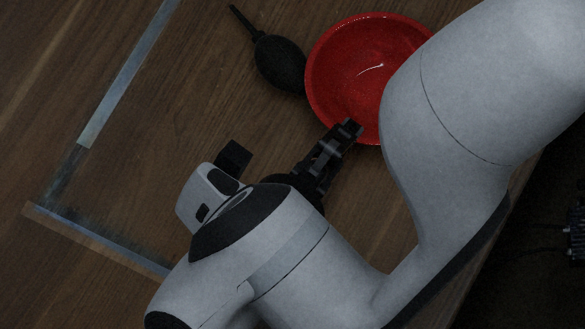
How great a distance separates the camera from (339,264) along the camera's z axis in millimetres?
1143

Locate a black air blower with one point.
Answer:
(280, 65)

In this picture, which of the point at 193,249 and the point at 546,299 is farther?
the point at 546,299

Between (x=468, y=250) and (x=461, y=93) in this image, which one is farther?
(x=468, y=250)

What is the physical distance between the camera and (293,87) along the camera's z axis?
1576 mm

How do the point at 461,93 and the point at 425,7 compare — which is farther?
the point at 425,7

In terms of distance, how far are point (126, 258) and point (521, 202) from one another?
109.0 centimetres

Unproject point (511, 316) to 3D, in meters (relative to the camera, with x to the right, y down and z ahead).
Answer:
(0.373, 0.259, 2.395)

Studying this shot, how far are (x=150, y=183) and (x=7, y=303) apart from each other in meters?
0.206

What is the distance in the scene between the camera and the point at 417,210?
1.025m

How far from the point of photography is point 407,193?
101.7 cm

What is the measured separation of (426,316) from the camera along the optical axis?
59.38 inches

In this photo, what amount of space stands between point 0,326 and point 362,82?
48.8 centimetres

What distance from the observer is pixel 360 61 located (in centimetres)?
161.4

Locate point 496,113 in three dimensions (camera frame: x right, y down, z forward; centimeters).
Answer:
(13.6, -3.4, 93.5)

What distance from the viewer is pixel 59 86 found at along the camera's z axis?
5.363ft

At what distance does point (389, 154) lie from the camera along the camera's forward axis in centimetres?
100.4

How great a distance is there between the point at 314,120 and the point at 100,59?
0.867 ft
